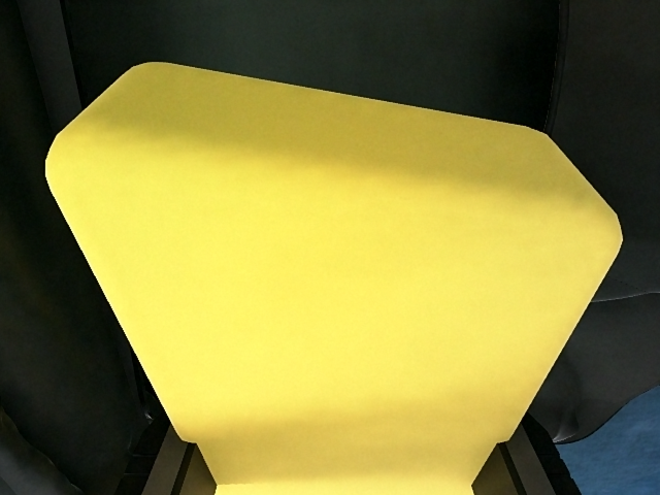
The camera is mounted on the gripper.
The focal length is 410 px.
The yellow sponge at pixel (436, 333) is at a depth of 5.8 cm.
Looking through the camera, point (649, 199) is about 9.8 cm away.
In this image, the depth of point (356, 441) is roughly 8.1 cm.
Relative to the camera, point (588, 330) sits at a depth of 17.2 cm.
